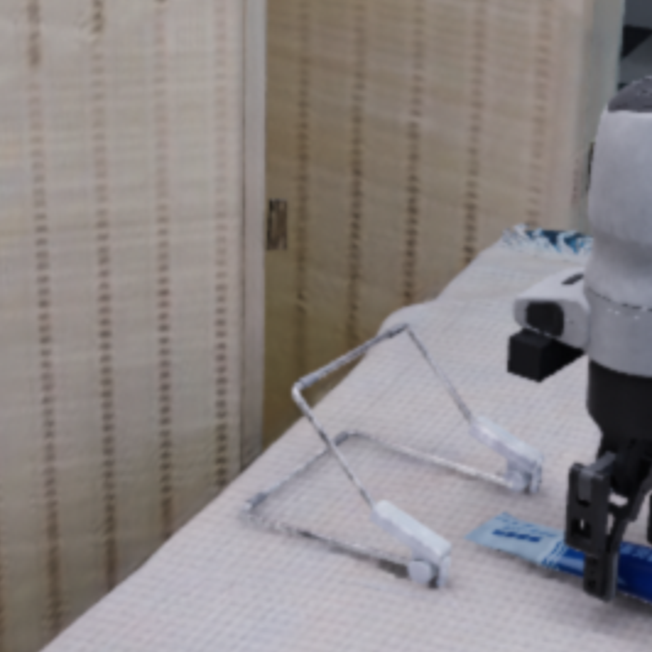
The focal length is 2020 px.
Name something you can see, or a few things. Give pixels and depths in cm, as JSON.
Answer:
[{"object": "silver metal folding stand", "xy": [437, 550], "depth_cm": 134.4}]

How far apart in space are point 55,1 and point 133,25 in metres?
0.08

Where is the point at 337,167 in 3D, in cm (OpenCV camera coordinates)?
(1.2, -16.7, 212.4)

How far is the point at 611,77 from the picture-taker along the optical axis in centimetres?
194.6

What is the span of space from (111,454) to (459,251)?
1.951 feet

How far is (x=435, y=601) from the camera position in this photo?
134.5cm

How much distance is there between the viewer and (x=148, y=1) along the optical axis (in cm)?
150.3

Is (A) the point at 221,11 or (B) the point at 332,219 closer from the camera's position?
(A) the point at 221,11

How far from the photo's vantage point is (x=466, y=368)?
1.66m

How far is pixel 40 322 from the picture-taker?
1.52m

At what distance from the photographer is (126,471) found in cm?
164.0

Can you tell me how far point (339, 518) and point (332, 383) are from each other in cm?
78.7

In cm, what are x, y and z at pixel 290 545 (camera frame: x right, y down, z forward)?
(-2.4, 15.1, 140.9)

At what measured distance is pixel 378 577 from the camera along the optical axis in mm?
1372

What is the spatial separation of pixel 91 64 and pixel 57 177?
8.6cm

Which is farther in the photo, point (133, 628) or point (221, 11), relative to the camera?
point (221, 11)

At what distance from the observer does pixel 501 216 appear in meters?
2.06

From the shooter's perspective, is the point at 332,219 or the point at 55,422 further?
the point at 332,219
